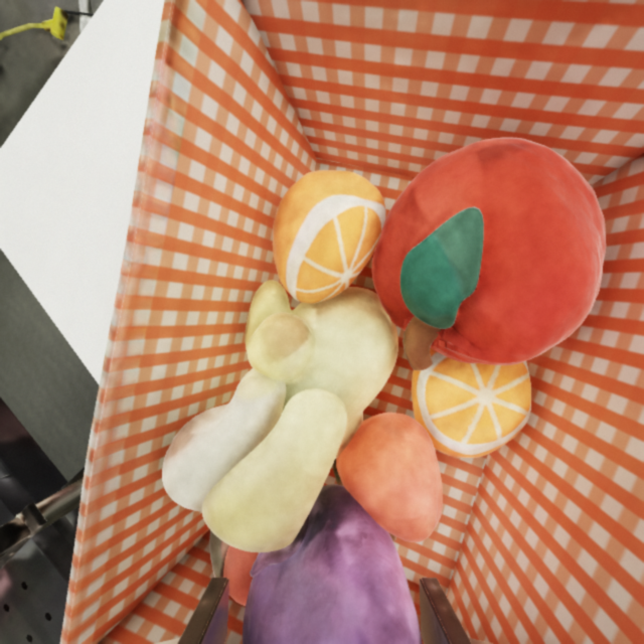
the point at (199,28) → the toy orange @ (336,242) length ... 0.078 metres
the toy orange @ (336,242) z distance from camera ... 0.124 metres
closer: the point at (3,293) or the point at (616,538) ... The point at (616,538)
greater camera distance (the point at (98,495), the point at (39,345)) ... The point at (39,345)
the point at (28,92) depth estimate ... 1.169 metres
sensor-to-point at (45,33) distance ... 1.137 metres
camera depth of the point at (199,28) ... 0.097 metres
